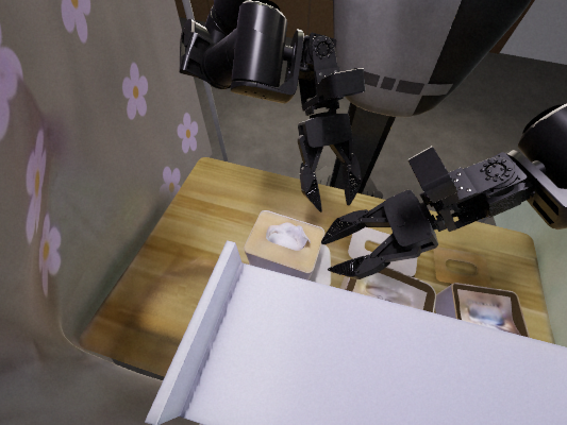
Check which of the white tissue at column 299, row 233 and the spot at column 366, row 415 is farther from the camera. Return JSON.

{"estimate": "white tissue at column 299, row 233"}

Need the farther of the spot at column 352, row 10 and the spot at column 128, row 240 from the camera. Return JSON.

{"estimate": "spot at column 128, row 240"}

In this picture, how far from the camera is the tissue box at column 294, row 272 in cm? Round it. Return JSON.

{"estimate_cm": 50}

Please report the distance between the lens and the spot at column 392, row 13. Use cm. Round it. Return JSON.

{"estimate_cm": 39}

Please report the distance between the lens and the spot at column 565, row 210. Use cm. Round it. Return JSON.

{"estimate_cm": 26}

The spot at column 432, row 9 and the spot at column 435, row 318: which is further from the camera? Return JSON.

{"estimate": "spot at column 432, row 9"}

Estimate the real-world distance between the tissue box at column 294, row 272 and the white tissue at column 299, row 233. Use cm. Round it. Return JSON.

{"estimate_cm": 8}

